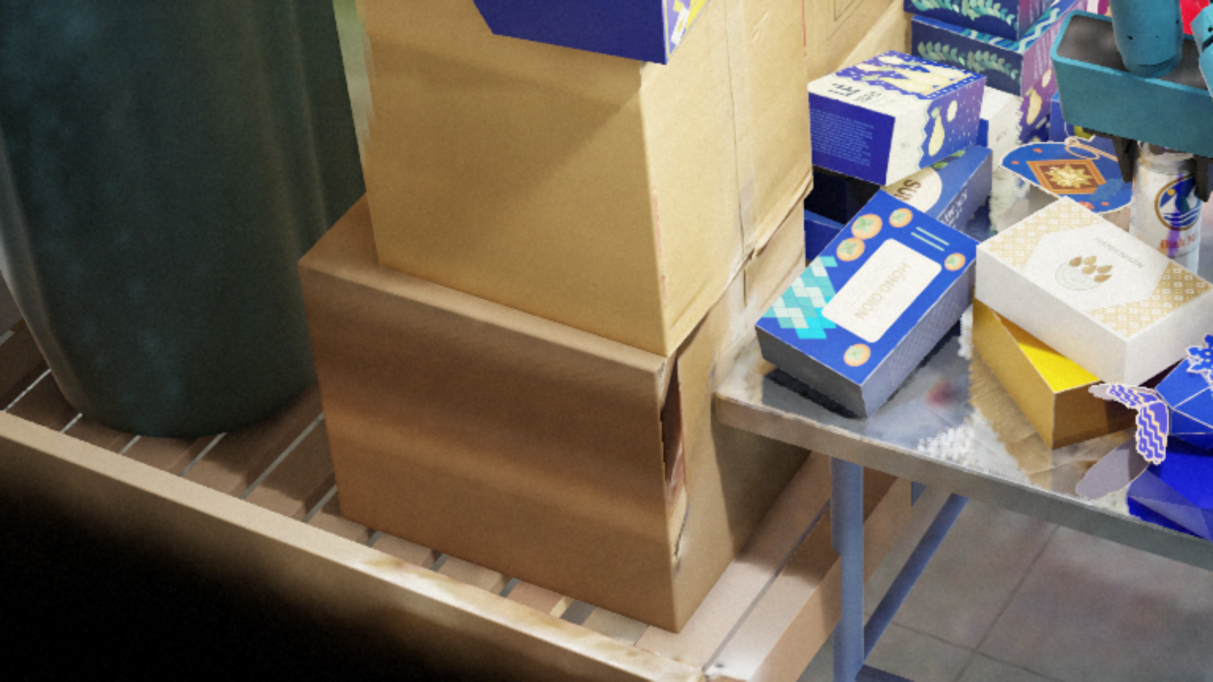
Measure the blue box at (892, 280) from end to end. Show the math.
Real size ≈ 16.5 cm
Edge pixels: (802, 382), (944, 223)
Size in pixels = √((944 - 802)² + (382 - 223)²) = 213 px
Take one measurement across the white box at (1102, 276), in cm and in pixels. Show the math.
Real size ≈ 10.7 cm
Edge pixels: (1056, 350), (1129, 235)
Size in pixels = √((1129 - 1056)² + (350 - 235)²) = 136 px
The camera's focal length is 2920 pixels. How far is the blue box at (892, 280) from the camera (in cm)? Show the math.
Depth = focal length × real size / size in pixels = 2920 × 16.5 / 213 = 226.2 cm
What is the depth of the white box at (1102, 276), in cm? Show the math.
Depth = focal length × real size / size in pixels = 2920 × 10.7 / 136 = 229.7 cm
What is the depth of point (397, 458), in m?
2.376
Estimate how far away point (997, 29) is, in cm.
241.4
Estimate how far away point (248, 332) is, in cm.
248.7
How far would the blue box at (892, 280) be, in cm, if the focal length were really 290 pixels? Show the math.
Depth = focal length × real size / size in pixels = 290 × 16.5 / 213 = 22.5 cm
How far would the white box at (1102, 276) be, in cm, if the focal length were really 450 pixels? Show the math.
Depth = focal length × real size / size in pixels = 450 × 10.7 / 136 = 35.4 cm
